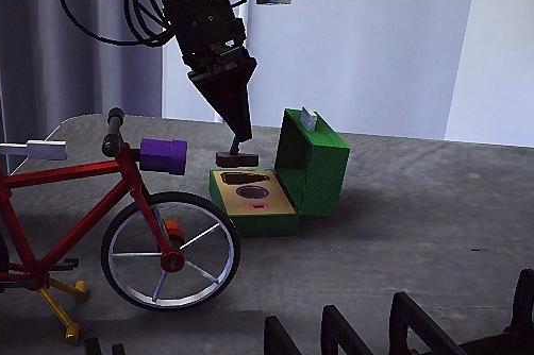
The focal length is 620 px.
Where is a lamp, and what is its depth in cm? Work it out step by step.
Position in the image: (163, 150)
Endpoints: (140, 154), (186, 158)
Span in the image = √((186 − 140)² + (158 − 154)²) = 46 px
Physical span ≈ 3.0 cm
Distance = focal length × physical span / span in the image = 620 × 3.0 / 46 = 40.4 cm
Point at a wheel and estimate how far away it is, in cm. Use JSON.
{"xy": [201, 296], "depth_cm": 47.6}
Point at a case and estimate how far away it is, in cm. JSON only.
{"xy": [312, 180], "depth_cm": 59.3}
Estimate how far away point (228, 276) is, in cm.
47.2
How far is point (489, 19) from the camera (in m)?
1.40
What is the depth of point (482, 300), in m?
0.54
